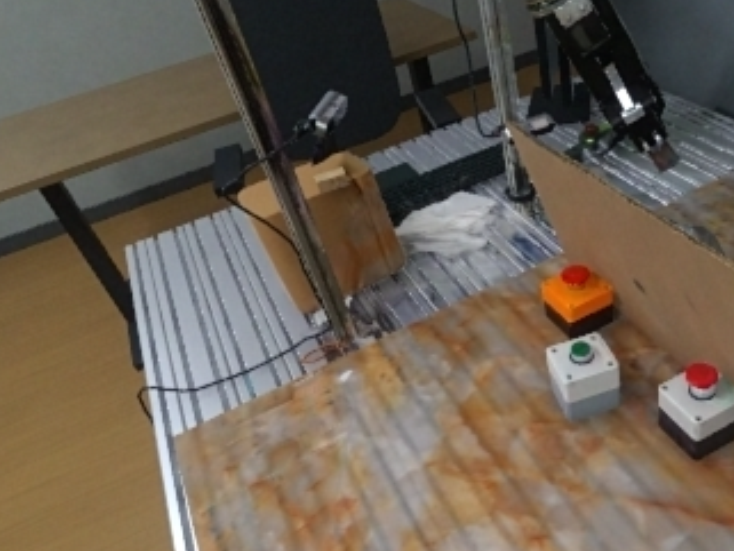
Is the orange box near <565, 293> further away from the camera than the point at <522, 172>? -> no
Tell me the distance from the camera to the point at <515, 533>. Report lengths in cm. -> 71 cm
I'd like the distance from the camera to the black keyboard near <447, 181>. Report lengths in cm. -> 137 cm
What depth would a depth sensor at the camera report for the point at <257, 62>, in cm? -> 202 cm
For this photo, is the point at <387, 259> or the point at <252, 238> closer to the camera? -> the point at <387, 259>
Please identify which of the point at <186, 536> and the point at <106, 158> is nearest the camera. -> the point at <186, 536>
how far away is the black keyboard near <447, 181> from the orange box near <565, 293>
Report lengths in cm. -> 51 cm
